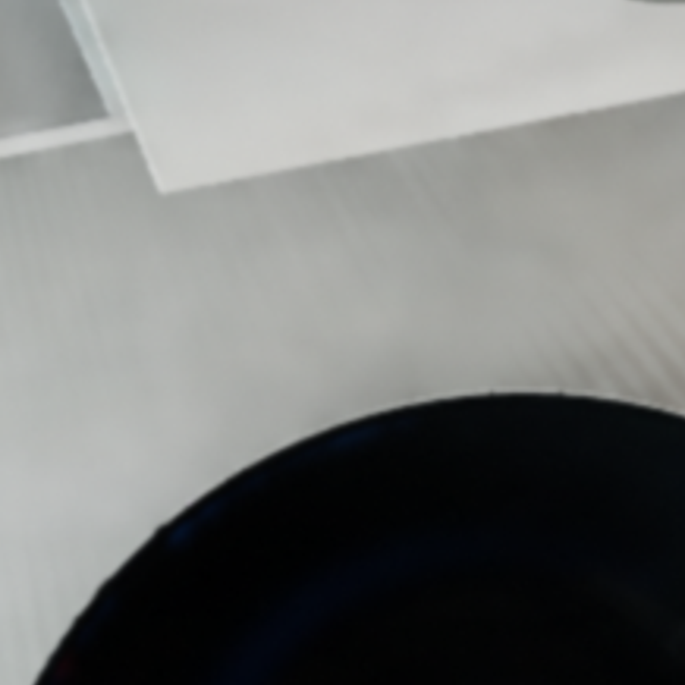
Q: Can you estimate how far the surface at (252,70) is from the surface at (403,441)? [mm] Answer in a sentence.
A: The vector from the surface at (403,441) to the surface at (252,70) has a length of 79 mm.
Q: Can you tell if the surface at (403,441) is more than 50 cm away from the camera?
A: no
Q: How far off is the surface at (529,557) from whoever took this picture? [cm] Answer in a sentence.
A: The surface at (529,557) lies at roughly 28.1 cm from the camera.
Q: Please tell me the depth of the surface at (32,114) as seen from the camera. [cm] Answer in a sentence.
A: Relative to the camera, the surface at (32,114) sits at a depth of 22.7 cm.
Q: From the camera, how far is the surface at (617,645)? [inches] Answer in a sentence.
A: The surface at (617,645) has a depth from the camera of 11.3 in.
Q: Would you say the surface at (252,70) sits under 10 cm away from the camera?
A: no
